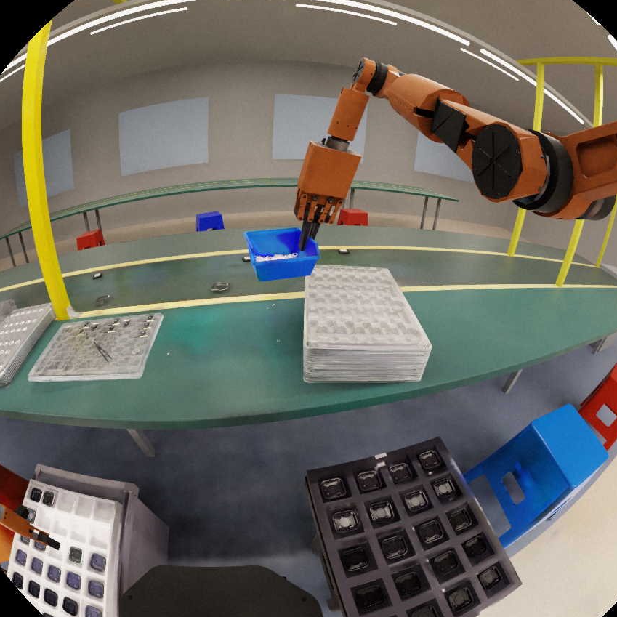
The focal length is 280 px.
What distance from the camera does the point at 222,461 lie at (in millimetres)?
1049

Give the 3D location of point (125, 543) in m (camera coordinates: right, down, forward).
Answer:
(-0.498, 0.606, 0.436)

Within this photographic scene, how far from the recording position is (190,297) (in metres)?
0.750

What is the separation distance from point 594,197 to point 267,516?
1.200m

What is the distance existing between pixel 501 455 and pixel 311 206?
1.044 metres

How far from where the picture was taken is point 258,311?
0.693 m

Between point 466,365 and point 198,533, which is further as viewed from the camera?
point 198,533

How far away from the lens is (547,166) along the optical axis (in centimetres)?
11.7

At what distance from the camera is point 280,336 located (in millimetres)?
608

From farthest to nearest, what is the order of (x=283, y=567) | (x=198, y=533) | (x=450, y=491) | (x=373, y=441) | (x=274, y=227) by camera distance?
(x=274, y=227) → (x=373, y=441) → (x=198, y=533) → (x=283, y=567) → (x=450, y=491)

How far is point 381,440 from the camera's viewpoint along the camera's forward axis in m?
1.168

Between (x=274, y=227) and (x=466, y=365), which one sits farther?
(x=274, y=227)

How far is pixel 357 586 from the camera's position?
32.4cm

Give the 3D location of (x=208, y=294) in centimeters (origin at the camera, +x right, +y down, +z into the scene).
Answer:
(-28.6, -4.1, 76.6)

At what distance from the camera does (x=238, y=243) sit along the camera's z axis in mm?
1160

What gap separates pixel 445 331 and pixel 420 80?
0.572 metres

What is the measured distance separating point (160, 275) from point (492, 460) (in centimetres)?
139.5
